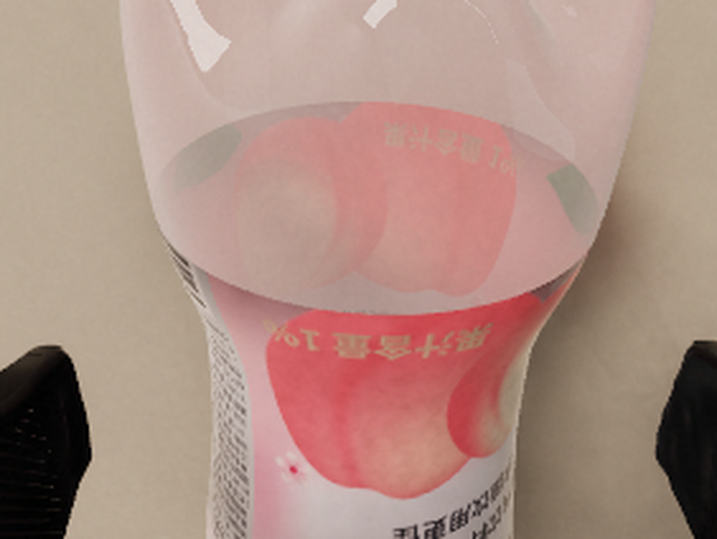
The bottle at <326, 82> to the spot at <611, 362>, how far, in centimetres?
13.2
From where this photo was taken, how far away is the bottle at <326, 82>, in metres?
0.068
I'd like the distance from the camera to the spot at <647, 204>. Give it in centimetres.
15.1
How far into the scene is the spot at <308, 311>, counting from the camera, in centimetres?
8.3
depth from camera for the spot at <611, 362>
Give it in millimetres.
175
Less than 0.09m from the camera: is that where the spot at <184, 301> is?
No.
